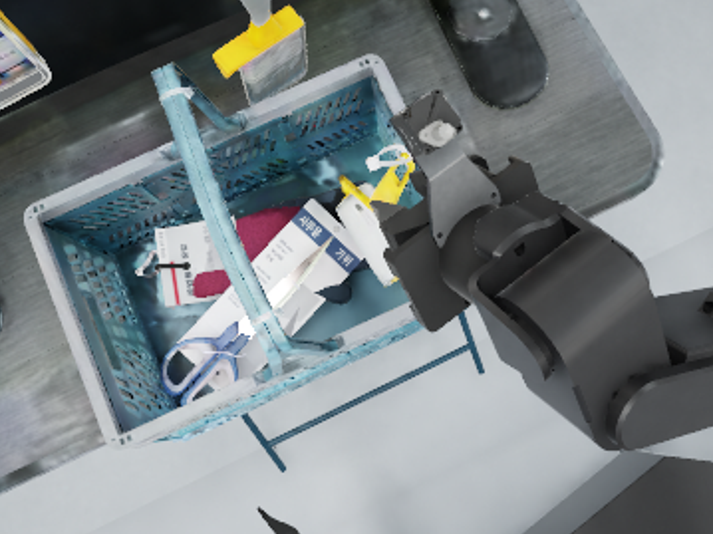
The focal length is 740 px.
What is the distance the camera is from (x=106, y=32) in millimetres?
685

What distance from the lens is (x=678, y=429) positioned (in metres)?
0.391

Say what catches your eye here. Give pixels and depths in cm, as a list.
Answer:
- blue basket (149, 340): 69.2 cm

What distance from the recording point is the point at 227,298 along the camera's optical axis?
675 mm

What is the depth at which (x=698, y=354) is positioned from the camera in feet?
1.275

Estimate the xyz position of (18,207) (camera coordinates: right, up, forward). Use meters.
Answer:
(-0.327, 0.058, 0.730)

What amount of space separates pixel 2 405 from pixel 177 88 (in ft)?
1.307

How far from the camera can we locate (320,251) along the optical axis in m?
0.669

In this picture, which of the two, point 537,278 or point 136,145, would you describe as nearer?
point 537,278

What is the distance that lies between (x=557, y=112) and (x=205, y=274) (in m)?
0.369

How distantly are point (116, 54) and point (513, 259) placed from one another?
0.501m

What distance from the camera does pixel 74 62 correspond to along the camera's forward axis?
0.705 metres

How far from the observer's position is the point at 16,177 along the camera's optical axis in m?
0.736

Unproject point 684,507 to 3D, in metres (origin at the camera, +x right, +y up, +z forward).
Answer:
(0.489, -0.359, 1.085)

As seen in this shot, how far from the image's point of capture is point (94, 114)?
743 millimetres

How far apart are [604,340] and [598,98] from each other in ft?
1.405

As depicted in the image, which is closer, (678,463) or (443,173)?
(443,173)

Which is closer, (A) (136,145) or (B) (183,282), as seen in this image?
(B) (183,282)
